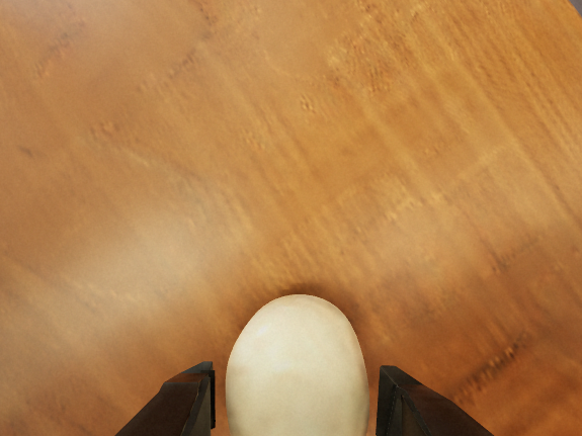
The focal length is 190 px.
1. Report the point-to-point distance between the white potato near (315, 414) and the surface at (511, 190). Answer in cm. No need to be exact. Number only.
11
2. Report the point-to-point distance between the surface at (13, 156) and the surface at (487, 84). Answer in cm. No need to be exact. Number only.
20
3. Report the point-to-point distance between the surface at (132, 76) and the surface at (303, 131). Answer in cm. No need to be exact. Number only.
8
